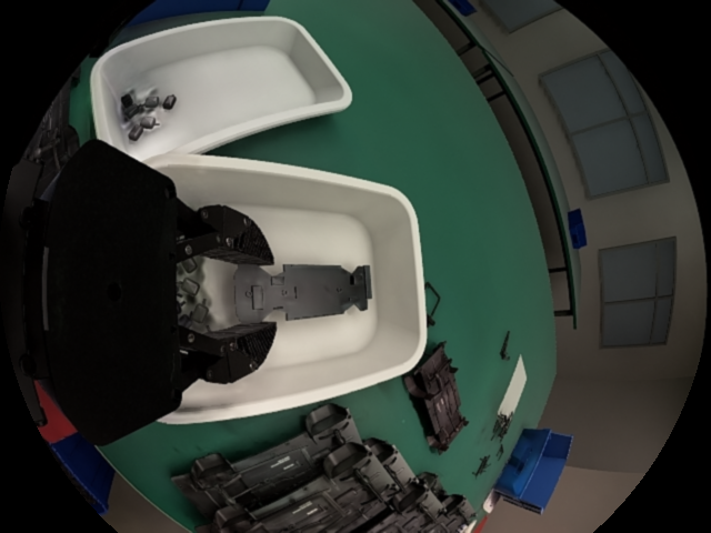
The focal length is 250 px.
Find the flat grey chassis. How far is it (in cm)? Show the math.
Location: (297, 295)
Endpoints: (303, 264), (303, 318)
Size in the image = 318 - 264 = 54 px
Physical size ≈ 4.6 cm
Depth = focal length * physical size / size in the image = 250 * 4.6 / 54 = 21.3 cm
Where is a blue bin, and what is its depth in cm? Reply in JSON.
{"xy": [550, 453], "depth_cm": 55.7}
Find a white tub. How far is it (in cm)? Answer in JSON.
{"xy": [216, 80], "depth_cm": 19.0}
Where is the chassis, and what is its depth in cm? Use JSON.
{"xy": [331, 503], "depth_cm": 14.4}
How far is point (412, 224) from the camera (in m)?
0.25
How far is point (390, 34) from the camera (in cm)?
40.6
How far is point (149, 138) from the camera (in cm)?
15.2
